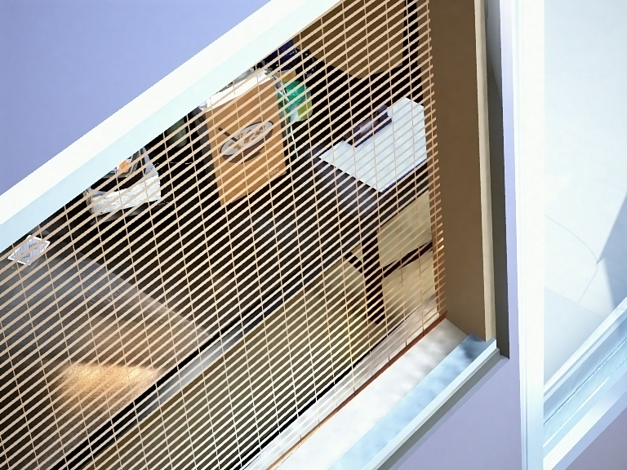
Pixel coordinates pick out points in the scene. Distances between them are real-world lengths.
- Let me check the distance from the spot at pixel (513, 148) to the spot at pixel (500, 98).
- 0.13 m
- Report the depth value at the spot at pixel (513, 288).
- 3.38 m
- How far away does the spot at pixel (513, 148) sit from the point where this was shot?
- 3.16 m
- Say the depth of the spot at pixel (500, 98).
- 3.06 m
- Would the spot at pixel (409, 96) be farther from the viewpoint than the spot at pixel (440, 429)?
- yes
